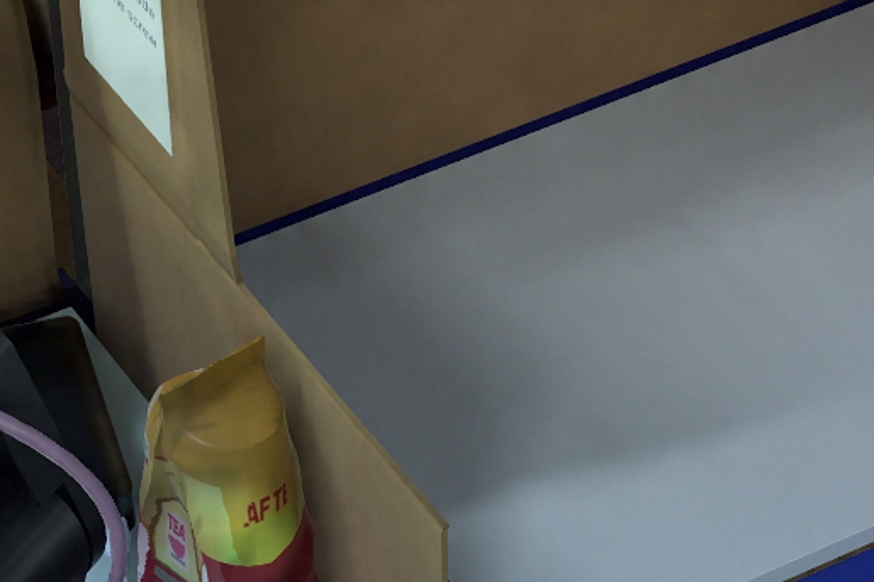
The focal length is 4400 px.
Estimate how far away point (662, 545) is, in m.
2.315
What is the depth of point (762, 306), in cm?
245.6
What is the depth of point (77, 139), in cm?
235.9
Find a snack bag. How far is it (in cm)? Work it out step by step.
Position in the image: (231, 494)
Edge pixels: (139, 526), (301, 490)
Apparent size = sqrt((301 - 139)^2 + (526 - 490)^2) = 166 px
Real size ≈ 8.6 cm
Depth = focal length * real size / apparent size = 4400 * 8.6 / 166 = 228.0 cm
